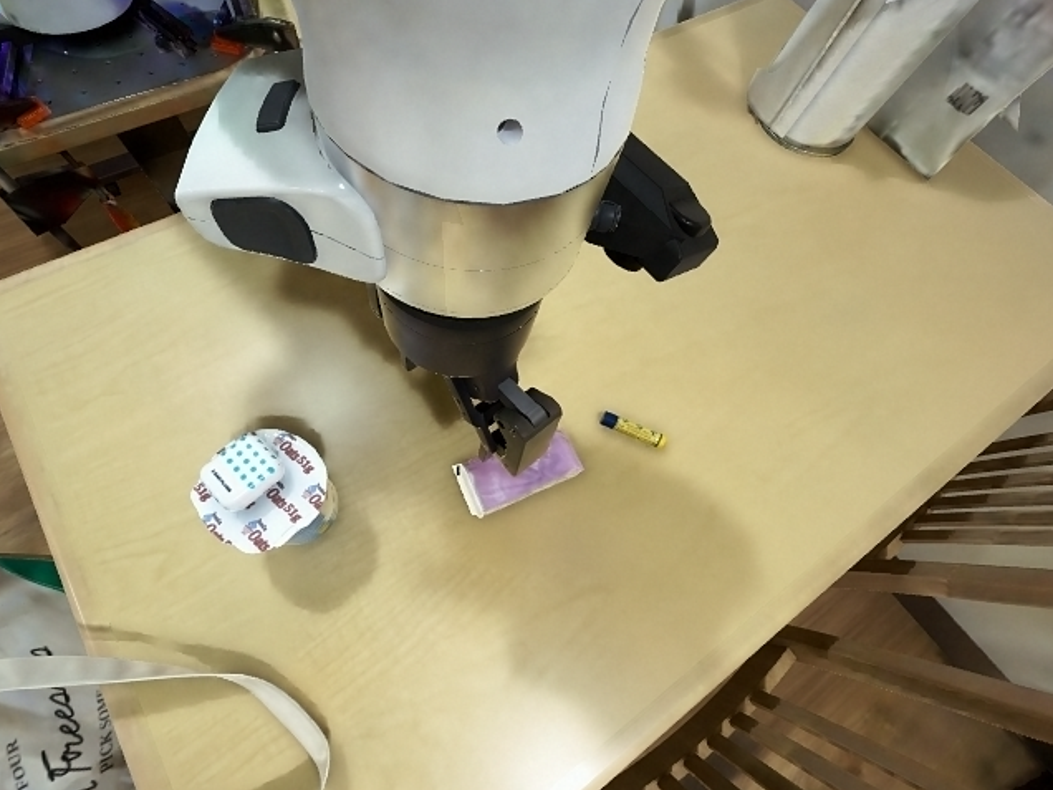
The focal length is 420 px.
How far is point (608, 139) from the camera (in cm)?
10.0
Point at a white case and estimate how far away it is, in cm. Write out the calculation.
Pixel: (252, 472)
Edges: (223, 450), (260, 495)
Size in pixels = √((260 − 223)² + (495 − 450)²) = 58 px
Actual size ≈ 4.3 cm
Depth = focal length × actual size ÷ size in pixels = 420 × 4.3 ÷ 58 = 31.1 cm
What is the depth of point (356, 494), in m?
0.416
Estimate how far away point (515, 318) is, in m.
0.161
